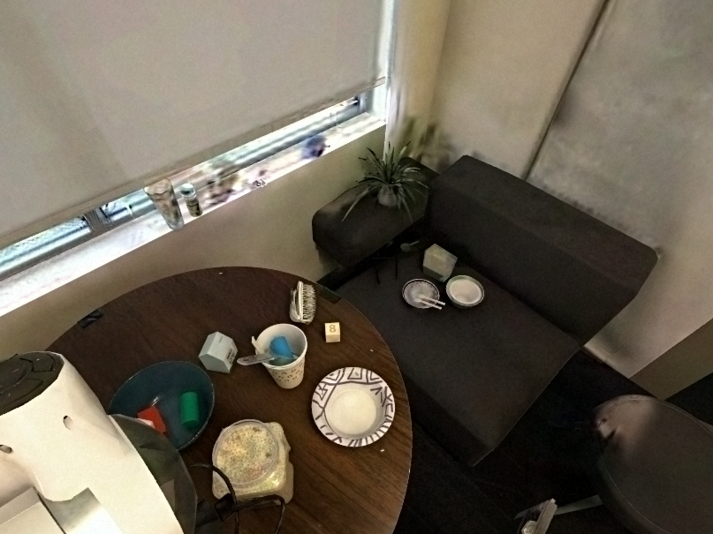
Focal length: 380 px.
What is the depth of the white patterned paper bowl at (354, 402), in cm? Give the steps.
True span ≈ 14.9 cm
Edges: (311, 406), (394, 406)
Apparent span = 394 - 311 = 83 px
Distance = focal length * true span / apparent span = 380 * 14.9 / 83 = 68.2 cm
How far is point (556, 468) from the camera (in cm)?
168.7
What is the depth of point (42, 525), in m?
0.202
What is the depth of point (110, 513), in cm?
21.5
